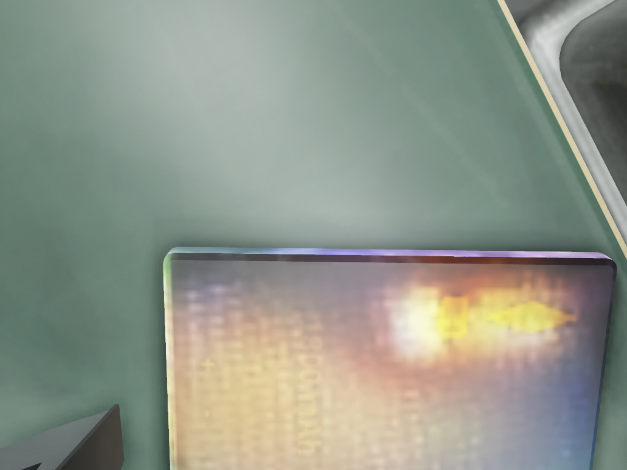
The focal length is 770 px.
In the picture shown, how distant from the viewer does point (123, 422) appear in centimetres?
12.8

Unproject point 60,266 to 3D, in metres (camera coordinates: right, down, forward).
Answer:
(-0.040, 0.005, 0.122)

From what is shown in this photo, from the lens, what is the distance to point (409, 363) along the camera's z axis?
0.12 metres

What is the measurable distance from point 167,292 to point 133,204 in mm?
15

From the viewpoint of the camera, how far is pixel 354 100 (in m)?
0.12

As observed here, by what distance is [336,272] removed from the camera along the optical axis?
0.12 m

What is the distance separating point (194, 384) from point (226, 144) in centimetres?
3.8

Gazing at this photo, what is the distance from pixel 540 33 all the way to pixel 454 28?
12.9 centimetres

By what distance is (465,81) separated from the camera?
0.12 metres

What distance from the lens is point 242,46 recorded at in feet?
0.37

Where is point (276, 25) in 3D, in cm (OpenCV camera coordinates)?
(-0.5, -3.1, 11.3)

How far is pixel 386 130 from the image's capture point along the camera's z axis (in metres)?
0.12

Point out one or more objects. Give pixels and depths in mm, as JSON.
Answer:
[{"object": "rectangular slab", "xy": [428, 334], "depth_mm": 119}]

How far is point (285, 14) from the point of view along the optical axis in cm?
11.3
